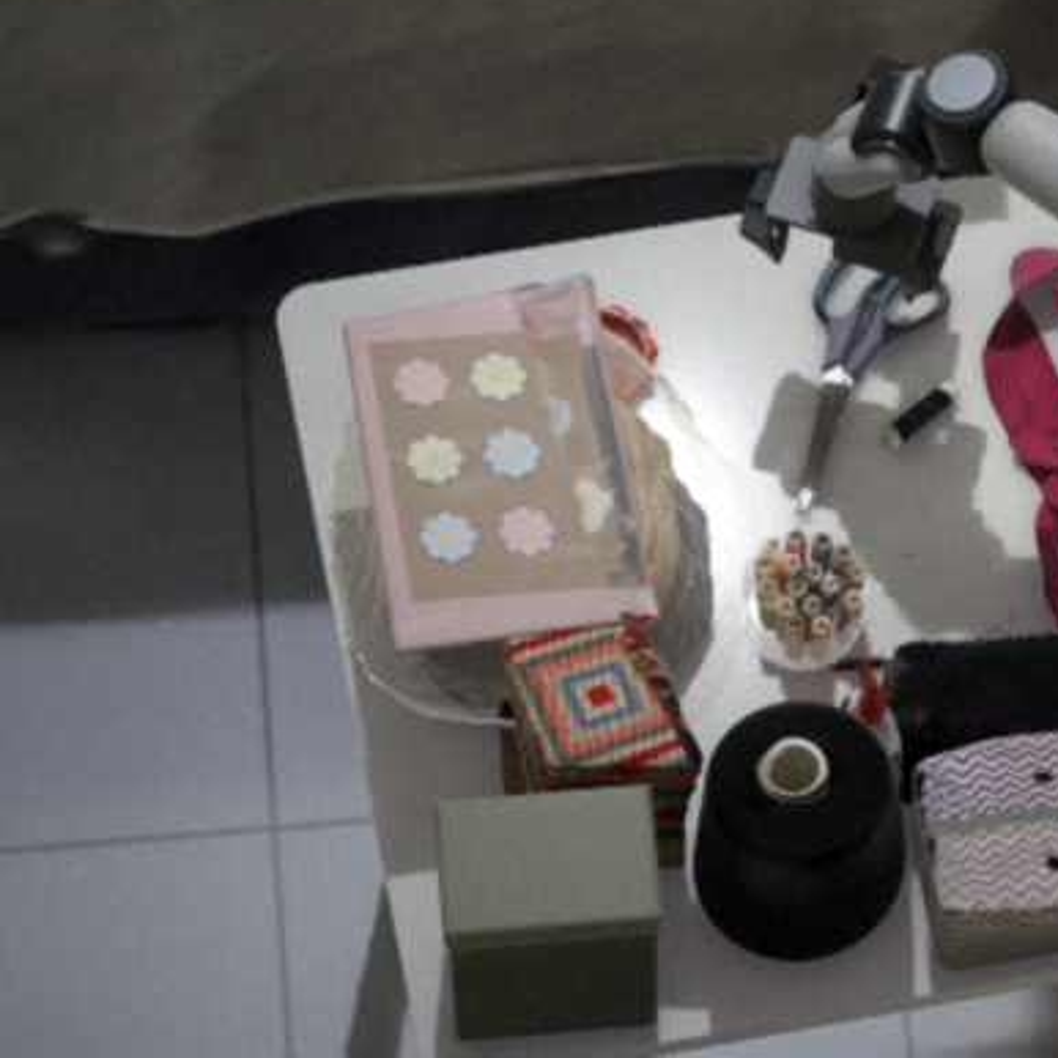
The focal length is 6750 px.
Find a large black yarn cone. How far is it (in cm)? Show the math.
Position in the image: (774, 823)
Edges: (696, 831), (903, 831)
Span in the image = 903 - 696 = 207 px
Real span: about 13.2 cm
Depth = focal length * real span / span in the image = 6750 * 13.2 / 207 = 430.4 cm
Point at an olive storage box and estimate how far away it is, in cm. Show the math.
Position in the image: (566, 971)
Edges: (452, 996), (657, 979)
Span in the image = sqrt((657 - 452)^2 + (996 - 979)^2) = 206 px
Real span: about 12.9 cm
Depth = focal length * real span / span in the image = 6750 * 12.9 / 206 = 422.7 cm
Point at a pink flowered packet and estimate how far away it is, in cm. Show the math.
Position in the image: (445, 470)
Edges: (370, 493), (624, 444)
Span in the image = sqrt((624 - 370)^2 + (493 - 444)^2) = 259 px
Real span: about 16.7 cm
Depth = focal length * real span / span in the image = 6750 * 16.7 / 259 = 435.2 cm
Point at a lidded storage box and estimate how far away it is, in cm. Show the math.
Position in the image: (571, 894)
Edges: (438, 876), (657, 858)
Span in the image = sqrt((657 - 438)^2 + (876 - 858)^2) = 220 px
Real span: about 13.5 cm
Depth = focal length * real span / span in the image = 6750 * 13.5 / 220 = 414.2 cm
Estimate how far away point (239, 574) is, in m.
5.30
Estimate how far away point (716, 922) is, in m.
4.32
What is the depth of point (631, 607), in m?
4.31
